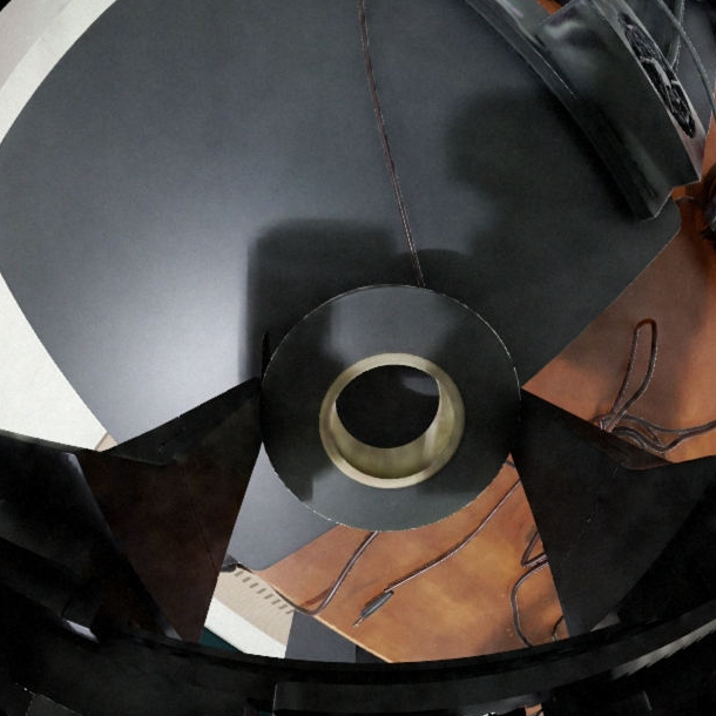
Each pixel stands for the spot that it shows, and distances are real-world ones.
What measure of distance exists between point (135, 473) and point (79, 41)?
0.710 ft

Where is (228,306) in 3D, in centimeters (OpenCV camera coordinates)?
(-4.8, -1.9, 13.2)

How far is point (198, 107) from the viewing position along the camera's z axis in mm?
115

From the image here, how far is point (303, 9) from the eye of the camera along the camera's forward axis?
0.104 m

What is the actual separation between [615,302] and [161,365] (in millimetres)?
226

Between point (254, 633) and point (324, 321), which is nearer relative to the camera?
point (324, 321)

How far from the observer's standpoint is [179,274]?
0.129 meters

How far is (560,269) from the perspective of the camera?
4.96 inches

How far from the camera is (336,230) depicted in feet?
0.411

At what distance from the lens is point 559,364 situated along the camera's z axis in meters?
0.179

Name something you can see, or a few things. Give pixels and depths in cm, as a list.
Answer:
- black electrical tape roll (429, 328): 9.2 cm

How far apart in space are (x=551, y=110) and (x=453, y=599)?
0.285 meters

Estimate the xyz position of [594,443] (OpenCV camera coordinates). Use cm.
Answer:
(5.2, 1.8, 6.9)

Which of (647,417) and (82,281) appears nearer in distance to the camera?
(82,281)

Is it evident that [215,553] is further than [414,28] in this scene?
No

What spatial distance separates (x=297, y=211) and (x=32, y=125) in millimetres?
160

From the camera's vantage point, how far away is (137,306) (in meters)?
0.132

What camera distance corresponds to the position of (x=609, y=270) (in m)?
0.125
